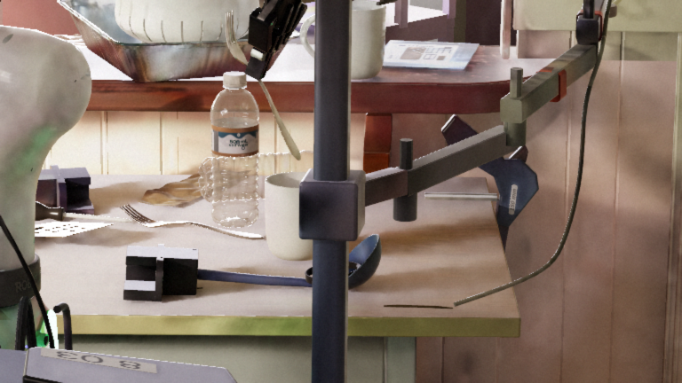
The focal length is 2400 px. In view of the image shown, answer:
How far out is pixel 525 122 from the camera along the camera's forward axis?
2.280 m

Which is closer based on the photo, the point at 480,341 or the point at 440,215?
the point at 440,215

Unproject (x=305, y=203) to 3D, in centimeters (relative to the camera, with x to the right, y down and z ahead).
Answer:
(-3.0, 1.0, 207.9)

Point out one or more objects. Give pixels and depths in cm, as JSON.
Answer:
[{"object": "fork", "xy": [289, 144], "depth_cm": 292.3}, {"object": "crumpled brown paper", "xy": [186, 188], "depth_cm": 326.5}, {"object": "black blocky stand", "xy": [141, 276], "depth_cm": 280.6}, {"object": "booklet", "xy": [418, 52], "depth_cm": 338.9}, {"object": "clear plastic bottle", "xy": [229, 116], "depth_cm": 304.3}]

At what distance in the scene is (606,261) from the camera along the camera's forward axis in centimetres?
345.1

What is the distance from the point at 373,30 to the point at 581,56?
822 mm

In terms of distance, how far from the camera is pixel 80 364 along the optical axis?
2.144 meters

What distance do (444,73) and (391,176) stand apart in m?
1.148

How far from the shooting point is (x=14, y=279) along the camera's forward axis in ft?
8.067

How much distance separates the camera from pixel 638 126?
3.401 metres

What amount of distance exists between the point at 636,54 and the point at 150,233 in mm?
770

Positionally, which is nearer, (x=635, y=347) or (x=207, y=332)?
(x=207, y=332)

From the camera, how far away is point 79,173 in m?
3.174

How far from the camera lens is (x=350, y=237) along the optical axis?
2080 millimetres

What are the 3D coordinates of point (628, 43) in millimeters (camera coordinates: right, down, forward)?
(404, -208, 3371)

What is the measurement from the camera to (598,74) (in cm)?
338.2

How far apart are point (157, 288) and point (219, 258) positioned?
19.7 cm
